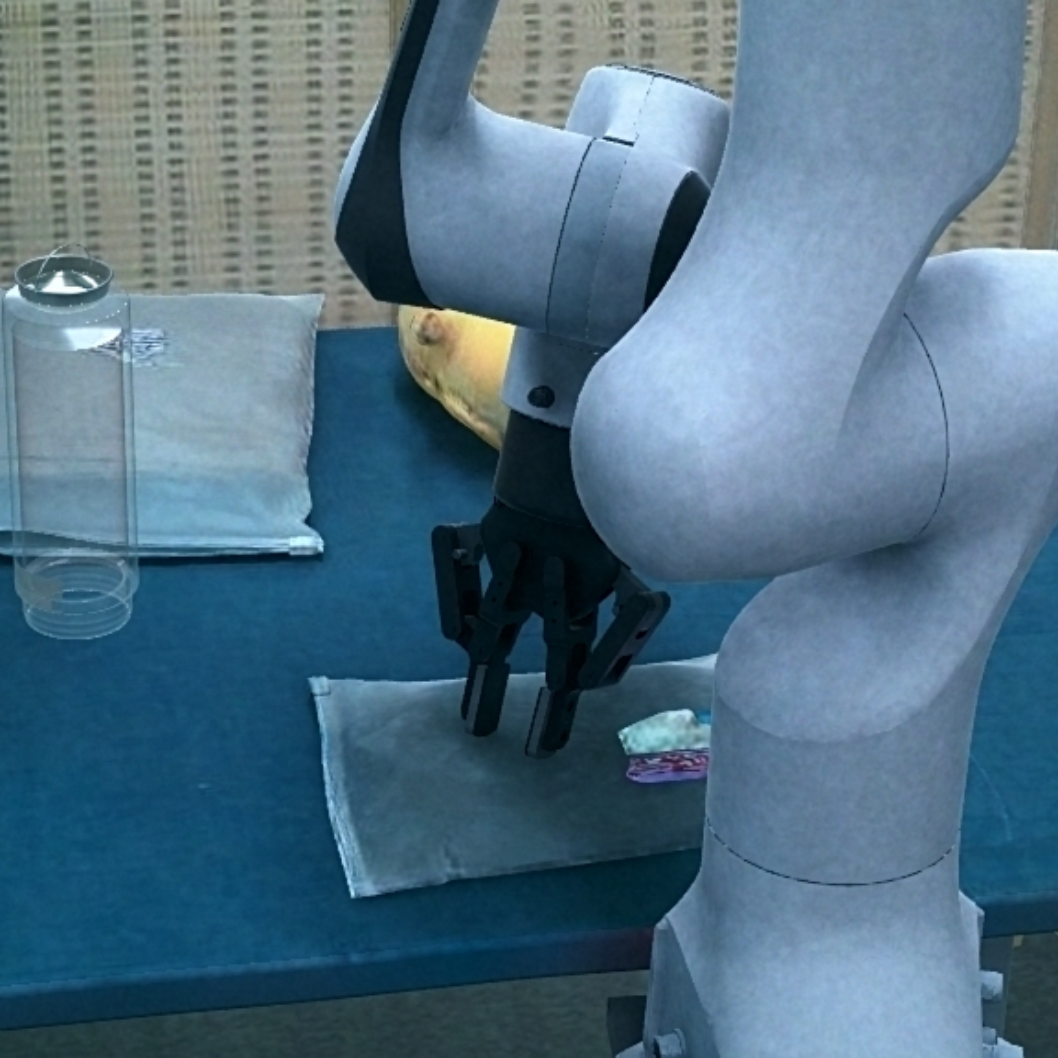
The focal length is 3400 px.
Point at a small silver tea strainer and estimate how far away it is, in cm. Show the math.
Location: (65, 283)
Endpoints: (23, 300), (106, 263)
Apparent size = sqrt((106 - 23)**2 + (300 - 263)**2) = 91 px
True size ~ 5.1 cm
Distance = focal length * true size / apparent size = 3400 * 5.1 / 91 = 190.5 cm
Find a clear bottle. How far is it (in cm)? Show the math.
Location: (78, 562)
Endpoints: (9, 463), (135, 458)
Apparent size = sqrt((135 - 9)**2 + (463 - 458)**2) = 126 px
True size ~ 6.7 cm
Distance = focal length * true size / apparent size = 3400 * 6.7 / 126 = 180.8 cm
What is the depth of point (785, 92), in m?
1.275
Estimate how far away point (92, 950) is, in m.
1.601
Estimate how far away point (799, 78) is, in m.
1.268
